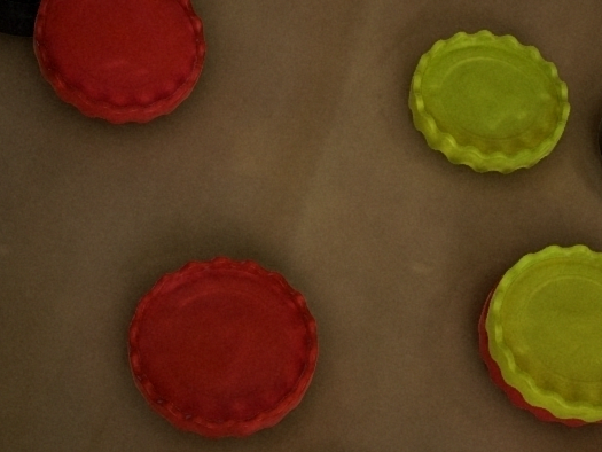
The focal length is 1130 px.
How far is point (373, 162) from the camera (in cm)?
21.6
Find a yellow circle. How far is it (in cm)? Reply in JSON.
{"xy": [583, 314], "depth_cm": 19.4}
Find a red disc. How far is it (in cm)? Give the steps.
Location: (194, 335)
Edges: (128, 347), (318, 347)
Span in pixels = 318 - 128 = 190 px
Real span ≈ 3.1 cm
Depth = focal length · real span / span in pixels = 1130 · 3.1 / 190 = 18.4 cm
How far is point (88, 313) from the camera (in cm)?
19.2
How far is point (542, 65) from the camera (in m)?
0.227
